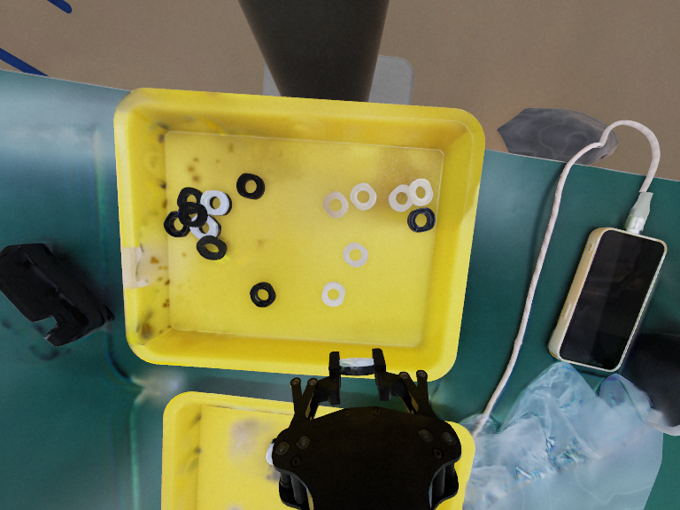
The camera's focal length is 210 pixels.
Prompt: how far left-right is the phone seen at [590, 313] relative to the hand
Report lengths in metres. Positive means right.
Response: 0.254

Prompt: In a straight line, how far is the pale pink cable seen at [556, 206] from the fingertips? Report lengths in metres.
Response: 0.248

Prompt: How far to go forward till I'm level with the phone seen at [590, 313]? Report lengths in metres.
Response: 0.059

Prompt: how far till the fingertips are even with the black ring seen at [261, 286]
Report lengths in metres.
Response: 0.065

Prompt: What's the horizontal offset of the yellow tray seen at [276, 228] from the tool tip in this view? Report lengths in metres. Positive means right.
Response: -0.081

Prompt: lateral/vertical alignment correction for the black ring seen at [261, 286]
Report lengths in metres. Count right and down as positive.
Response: (-0.096, -0.038)

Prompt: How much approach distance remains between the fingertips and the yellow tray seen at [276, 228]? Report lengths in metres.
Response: 0.082

